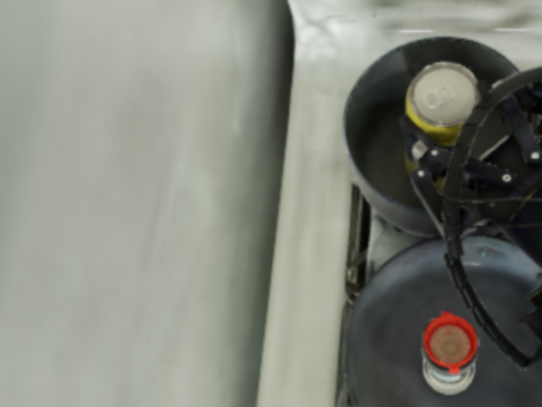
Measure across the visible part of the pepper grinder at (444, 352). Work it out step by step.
Actual size ≈ 3.9 cm
Opposite edges: (422, 352), (477, 352)
Size in the image = 477 − 422 = 55 px
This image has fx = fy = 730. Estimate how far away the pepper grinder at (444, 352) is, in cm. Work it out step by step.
Distance = focal length × actual size / size in the image = 730 × 3.9 / 55 = 51.8 cm
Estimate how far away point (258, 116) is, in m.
0.77
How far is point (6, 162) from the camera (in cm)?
33.9
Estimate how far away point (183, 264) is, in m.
0.57
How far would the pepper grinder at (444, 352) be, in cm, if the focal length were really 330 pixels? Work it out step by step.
Distance = focal length × actual size / size in the image = 330 × 3.9 / 55 = 23.4 cm
